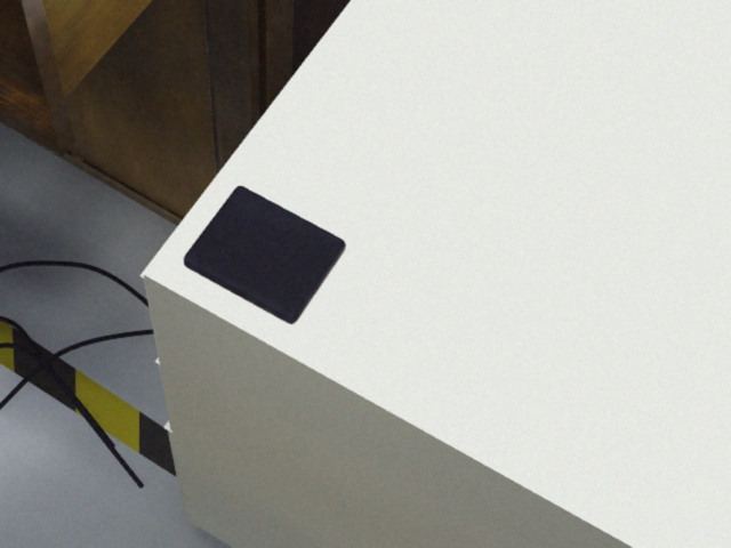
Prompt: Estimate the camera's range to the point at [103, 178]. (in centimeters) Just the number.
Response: 128.4

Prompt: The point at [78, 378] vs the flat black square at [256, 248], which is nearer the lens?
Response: flat black square at [256, 248]

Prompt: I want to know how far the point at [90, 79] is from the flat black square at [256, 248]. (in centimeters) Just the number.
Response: 47.8

